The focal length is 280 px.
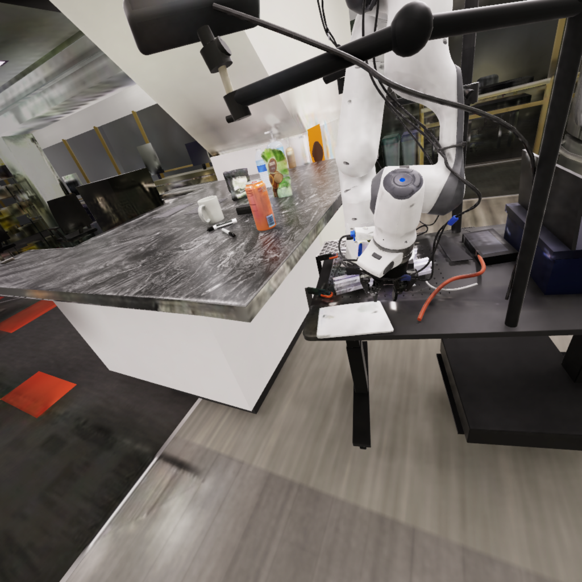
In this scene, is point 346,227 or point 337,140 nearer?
point 337,140

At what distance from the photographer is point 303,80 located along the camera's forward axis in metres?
0.368

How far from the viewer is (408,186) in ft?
1.612

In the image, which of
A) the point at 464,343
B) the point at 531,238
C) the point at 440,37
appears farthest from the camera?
the point at 464,343

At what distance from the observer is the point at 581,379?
102.0cm

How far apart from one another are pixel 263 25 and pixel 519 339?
1477 mm

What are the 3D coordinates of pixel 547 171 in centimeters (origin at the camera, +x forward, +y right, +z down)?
(48.9, 44.7, -20.8)

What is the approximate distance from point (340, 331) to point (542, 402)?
84.2 cm

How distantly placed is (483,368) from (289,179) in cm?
114.5

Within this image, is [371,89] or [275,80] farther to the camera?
[371,89]

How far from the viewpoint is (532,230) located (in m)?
0.546

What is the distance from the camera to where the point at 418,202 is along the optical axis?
498 millimetres

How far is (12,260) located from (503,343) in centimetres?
249.3

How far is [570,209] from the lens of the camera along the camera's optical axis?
0.643 meters

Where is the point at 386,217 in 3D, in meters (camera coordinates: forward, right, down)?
(0.526, 0.179, -0.138)

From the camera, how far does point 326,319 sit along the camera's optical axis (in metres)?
0.844

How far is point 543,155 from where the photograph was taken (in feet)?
1.585
